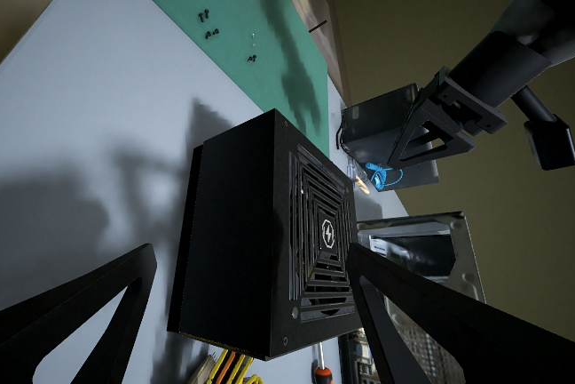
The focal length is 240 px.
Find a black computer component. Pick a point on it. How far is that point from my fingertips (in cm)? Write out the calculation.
Where the fingertips would meet: pixel (250, 253), depth: about 11.4 cm
Black computer component: pixel (253, 300), depth: about 12.8 cm
Ahead = object depth - fingertip depth = 12.8 - 11.4 = 1.4 cm
Right of the fingertips: about 0.1 cm
Down from the fingertips: about 2.8 cm
Straight-line distance = sqrt(ahead^2 + right^2 + down^2) = sqrt(1.4^2 + 0.1^2 + 2.8^2) = 3.1 cm
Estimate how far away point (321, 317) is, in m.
0.158
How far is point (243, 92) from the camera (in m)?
0.288
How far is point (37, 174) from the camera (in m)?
0.128
